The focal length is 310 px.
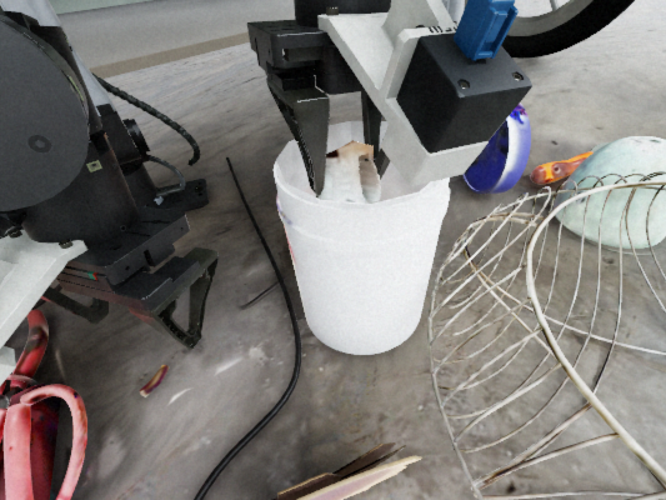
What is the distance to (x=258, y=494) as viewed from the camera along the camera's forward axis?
0.216 meters

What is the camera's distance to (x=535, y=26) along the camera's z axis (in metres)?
0.845

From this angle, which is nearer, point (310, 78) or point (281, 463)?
point (310, 78)

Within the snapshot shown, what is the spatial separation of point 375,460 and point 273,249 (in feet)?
0.895

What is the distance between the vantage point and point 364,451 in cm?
23.0

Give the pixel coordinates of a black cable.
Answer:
[203, 489]

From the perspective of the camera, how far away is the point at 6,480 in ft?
0.648

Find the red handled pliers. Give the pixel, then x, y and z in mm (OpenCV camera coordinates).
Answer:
(31, 355), at (-284, 99, 293)

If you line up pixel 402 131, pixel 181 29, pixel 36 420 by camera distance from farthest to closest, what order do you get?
pixel 181 29 → pixel 36 420 → pixel 402 131

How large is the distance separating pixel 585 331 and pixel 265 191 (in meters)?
0.434

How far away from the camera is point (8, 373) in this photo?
0.512 feet

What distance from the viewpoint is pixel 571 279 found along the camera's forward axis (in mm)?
329

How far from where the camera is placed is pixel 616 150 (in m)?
0.337

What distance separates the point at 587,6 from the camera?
2.436ft

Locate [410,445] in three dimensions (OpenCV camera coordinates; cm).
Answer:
(5.7, 14.5, 23.0)

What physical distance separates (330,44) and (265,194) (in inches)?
14.29

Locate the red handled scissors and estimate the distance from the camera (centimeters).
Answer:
(19,479), 19.8 centimeters

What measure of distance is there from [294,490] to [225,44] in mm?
1653

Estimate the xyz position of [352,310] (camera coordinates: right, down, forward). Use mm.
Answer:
(15, 46, 236)

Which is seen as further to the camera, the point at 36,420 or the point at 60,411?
the point at 60,411

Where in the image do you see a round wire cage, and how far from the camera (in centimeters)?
[477, 484], 14.8 centimeters
